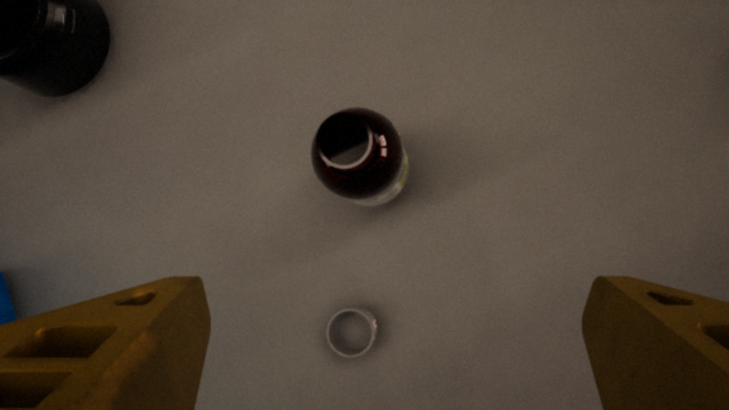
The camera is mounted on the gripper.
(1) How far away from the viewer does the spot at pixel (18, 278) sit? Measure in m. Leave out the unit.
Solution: 0.384
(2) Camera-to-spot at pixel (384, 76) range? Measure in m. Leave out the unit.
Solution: 0.360
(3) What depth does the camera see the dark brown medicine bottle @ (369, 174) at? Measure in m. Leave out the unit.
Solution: 0.264
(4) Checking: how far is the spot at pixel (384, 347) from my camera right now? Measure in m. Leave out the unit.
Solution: 0.350
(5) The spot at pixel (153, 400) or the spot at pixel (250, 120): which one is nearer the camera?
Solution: spot at pixel (153, 400)
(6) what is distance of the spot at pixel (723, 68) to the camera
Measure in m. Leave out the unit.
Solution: 0.333
